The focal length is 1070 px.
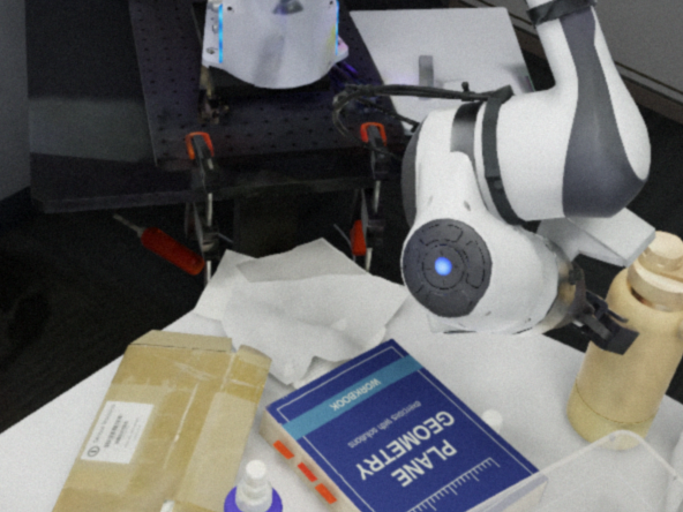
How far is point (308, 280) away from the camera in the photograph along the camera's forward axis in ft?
4.248

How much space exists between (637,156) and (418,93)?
17.4 centimetres

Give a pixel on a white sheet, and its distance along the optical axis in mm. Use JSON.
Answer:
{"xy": [282, 330], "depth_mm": 1242}

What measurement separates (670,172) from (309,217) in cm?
98.8

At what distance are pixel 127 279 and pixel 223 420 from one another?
4.266 feet

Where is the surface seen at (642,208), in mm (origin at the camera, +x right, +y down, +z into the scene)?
(753, -120, 2686)

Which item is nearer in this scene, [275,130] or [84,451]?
[84,451]

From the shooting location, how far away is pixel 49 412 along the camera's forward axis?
113.9 centimetres

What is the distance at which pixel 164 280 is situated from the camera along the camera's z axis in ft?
7.636

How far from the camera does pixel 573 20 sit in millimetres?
738

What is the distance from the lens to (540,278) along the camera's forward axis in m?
0.810

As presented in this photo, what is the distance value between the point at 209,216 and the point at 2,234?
130.3 cm

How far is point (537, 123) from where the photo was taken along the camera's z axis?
767mm

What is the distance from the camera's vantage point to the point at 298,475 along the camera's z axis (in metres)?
1.107

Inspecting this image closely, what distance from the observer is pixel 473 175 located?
78.5 cm

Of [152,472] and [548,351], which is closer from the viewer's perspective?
[152,472]

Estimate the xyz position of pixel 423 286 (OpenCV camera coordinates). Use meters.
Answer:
(0.059, 0.022, 0.764)

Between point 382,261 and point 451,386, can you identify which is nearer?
point 451,386
